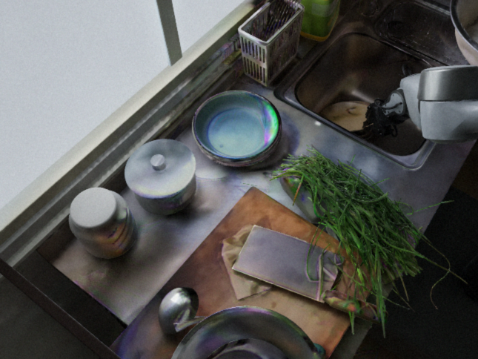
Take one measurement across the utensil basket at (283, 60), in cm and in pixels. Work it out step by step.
Real span: about 21.1 cm
Opposite edges: (243, 66), (303, 5)
Apparent span = sqrt((303 - 243)^2 + (66 - 5)^2) = 86 px
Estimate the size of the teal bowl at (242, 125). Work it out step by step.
Real span: about 19.6 cm
Opposite edges: (192, 125), (279, 125)
Apparent span = 279 - 192 = 87 px
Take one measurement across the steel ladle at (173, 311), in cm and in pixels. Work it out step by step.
Real span: about 8.0 cm
Opposite edges: (158, 319), (198, 299)
Apparent span = sqrt((198 - 158)^2 + (319 - 299)^2) = 45 px
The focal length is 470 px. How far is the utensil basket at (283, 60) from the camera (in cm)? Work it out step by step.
Depth = focal length * real span / apparent span = 470 * 21.1 / 86 = 115.3 cm
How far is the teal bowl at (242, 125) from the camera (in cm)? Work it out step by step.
Depth = focal length * real span / apparent span = 470 * 19.6 / 87 = 105.9 cm
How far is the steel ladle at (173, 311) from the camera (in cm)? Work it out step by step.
Depth = focal length * real span / apparent span = 470 * 8.0 / 45 = 83.6 cm
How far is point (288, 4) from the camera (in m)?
1.157
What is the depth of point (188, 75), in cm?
107.7
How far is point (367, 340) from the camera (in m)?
1.624
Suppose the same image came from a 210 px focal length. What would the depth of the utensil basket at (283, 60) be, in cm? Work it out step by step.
Depth = focal length * real span / apparent span = 210 * 21.1 / 86 = 51.5 cm
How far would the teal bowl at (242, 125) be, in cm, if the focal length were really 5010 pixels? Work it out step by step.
Depth = focal length * real span / apparent span = 5010 * 19.6 / 87 = 1128.7 cm
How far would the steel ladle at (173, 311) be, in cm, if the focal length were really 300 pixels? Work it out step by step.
Depth = focal length * real span / apparent span = 300 * 8.0 / 45 = 53.3 cm
